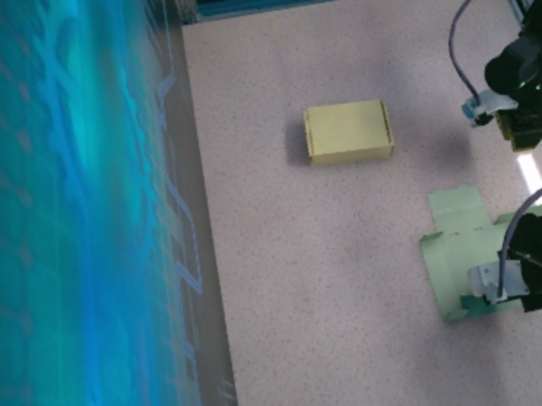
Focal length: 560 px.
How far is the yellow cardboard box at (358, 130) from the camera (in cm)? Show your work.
True size ≈ 15.5 cm
Opposite edges: (306, 137), (389, 126)
Size in the image = √((389 - 306)² + (137 - 126)²) = 84 px
Depth = focal length · true size / size in the image = 560 · 15.5 / 84 = 103.3 cm
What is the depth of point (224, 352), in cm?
86.7
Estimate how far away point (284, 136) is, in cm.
107.3
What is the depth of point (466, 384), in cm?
89.3
